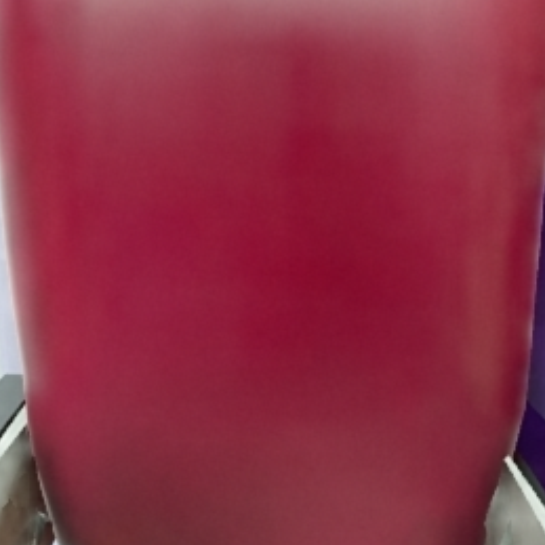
Prompt: Can you tell me which is farther away, the spot at pixel (543, 506) or the spot at pixel (543, 266)?
Response: spot at pixel (543, 266)

Prompt: Estimate the distance between the camera and the shiny red packet near (335, 344). I need it in centimeters.
Response: 5

Prompt: What distance is there between the shiny red packet near (335, 344) and the spot at pixel (64, 541) in centimeters?
Response: 3

Prompt: Find the depth of the spot at pixel (5, 440). I need it in centimeters.
Response: 6

Prompt: What's the depth to the spot at pixel (123, 87) in centimeters?
Response: 5

